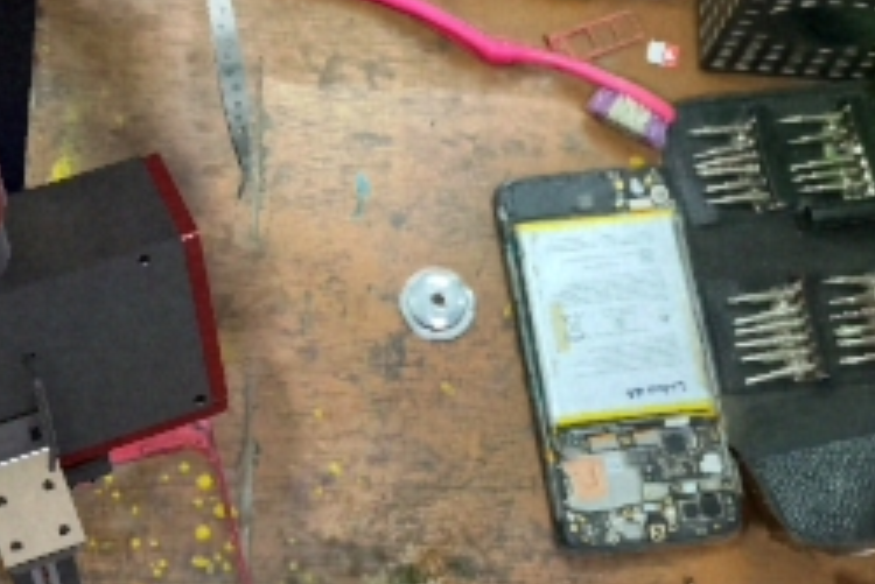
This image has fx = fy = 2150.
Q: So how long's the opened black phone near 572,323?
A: 15.8cm
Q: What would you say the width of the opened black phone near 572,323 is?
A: 7.3cm
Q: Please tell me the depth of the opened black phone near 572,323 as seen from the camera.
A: 84.2cm
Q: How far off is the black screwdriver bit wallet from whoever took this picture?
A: 86.8cm
